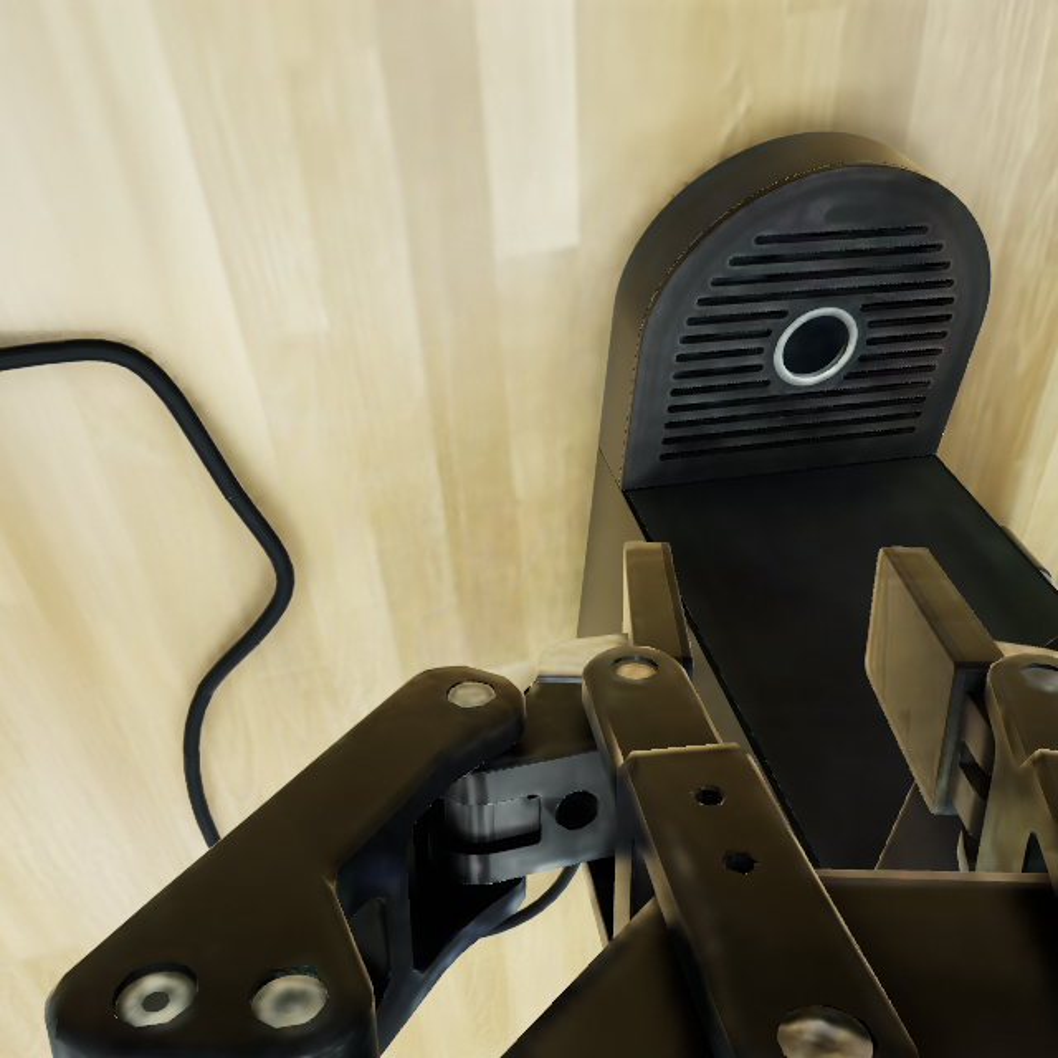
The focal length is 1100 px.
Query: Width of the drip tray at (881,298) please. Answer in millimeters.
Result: 123 mm.
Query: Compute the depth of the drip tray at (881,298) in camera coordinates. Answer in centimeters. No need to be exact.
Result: 35 cm.
